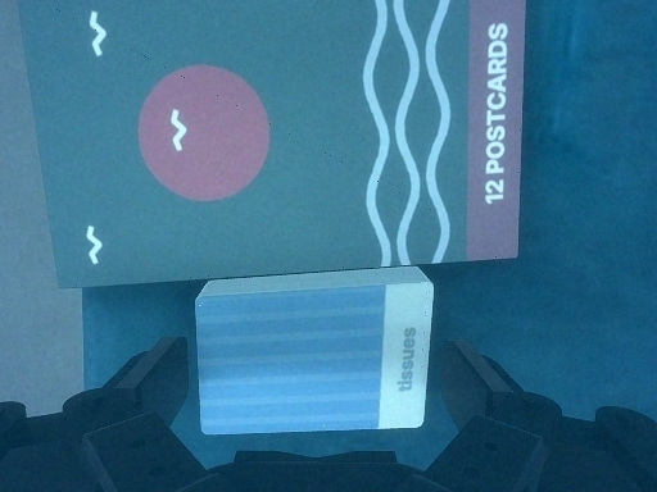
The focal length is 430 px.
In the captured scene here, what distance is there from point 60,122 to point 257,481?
0.124m

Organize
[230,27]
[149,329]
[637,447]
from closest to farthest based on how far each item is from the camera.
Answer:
[637,447] → [230,27] → [149,329]

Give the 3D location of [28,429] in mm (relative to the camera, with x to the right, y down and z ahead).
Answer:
(-66, 40, 94)

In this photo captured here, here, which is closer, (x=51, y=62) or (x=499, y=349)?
(x=51, y=62)

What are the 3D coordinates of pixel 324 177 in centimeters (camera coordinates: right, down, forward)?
(-0.1, -2.2, 14.1)

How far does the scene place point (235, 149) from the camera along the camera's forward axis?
13.9 cm

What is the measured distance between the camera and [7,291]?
91.7 centimetres

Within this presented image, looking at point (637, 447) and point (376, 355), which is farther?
point (376, 355)

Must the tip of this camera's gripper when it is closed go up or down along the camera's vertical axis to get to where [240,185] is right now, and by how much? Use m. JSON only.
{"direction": "up", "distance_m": 0.059}

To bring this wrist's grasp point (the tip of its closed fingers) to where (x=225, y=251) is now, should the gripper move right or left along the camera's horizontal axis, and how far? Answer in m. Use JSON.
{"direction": "left", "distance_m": 0.030}

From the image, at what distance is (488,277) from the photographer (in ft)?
0.550

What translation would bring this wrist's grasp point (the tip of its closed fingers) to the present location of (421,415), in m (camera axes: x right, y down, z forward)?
(0.037, 0.021, 0.003)

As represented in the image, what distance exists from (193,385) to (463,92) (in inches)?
5.81

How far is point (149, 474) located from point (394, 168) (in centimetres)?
10.8

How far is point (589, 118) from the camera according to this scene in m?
0.158

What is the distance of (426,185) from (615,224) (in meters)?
0.082

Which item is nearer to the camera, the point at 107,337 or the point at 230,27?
the point at 230,27

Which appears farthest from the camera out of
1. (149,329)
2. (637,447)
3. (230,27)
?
(149,329)

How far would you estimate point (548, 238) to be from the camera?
166 millimetres

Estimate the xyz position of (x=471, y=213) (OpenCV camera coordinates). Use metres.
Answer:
(0.048, -0.011, 0.144)

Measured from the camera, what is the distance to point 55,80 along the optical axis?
0.133m

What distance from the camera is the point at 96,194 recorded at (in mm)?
140

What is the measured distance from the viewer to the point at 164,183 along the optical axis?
0.459ft

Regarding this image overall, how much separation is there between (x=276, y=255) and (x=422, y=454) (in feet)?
0.354

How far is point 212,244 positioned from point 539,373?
139mm

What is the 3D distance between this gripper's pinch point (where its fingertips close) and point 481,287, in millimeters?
71

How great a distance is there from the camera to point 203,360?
0.147 m
